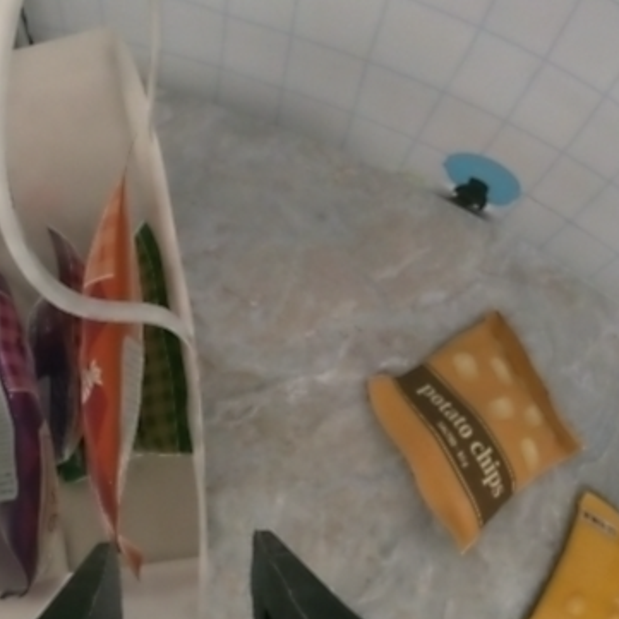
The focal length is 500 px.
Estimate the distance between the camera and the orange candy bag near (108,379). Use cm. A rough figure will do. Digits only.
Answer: 15
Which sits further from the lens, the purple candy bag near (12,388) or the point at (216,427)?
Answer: point at (216,427)
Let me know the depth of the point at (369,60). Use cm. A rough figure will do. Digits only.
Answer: 45
